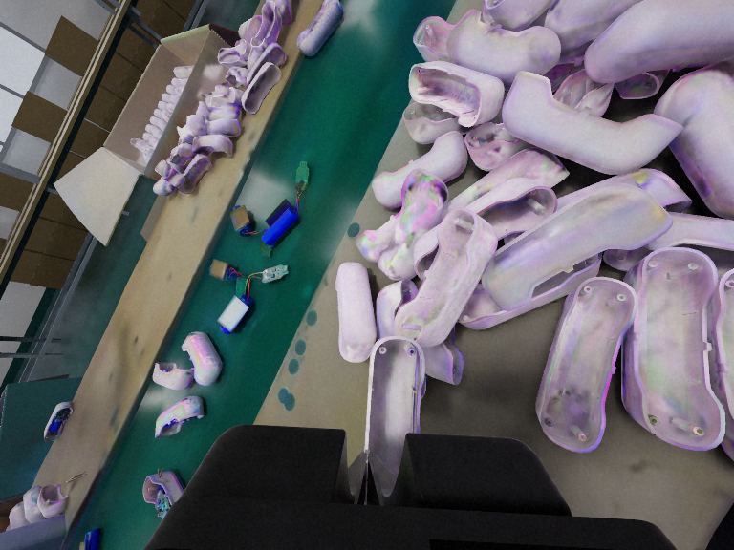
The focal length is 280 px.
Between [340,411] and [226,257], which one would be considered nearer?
[340,411]

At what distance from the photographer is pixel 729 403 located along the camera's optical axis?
0.401 ft

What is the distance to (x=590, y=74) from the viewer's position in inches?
6.54

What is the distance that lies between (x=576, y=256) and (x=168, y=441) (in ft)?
1.827

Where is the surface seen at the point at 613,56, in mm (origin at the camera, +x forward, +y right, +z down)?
(152, 136, -121)

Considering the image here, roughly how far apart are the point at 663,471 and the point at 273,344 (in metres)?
0.337

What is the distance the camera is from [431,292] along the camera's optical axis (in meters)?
0.193

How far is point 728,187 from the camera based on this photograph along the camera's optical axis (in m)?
0.135

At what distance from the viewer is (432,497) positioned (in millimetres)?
35

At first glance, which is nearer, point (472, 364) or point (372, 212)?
point (472, 364)

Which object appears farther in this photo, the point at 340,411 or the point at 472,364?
the point at 340,411

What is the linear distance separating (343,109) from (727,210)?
1.255 feet

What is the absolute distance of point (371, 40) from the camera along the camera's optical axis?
390 mm

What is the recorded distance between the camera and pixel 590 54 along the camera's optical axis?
16.3cm

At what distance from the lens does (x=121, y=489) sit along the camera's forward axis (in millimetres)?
456

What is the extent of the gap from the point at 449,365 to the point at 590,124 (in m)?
0.165

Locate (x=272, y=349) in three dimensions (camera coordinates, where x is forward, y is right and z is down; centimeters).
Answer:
(34.2, -11.7, 9.3)

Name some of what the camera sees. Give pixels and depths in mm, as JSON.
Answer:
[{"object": "shell", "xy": [596, 319], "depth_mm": 170}]
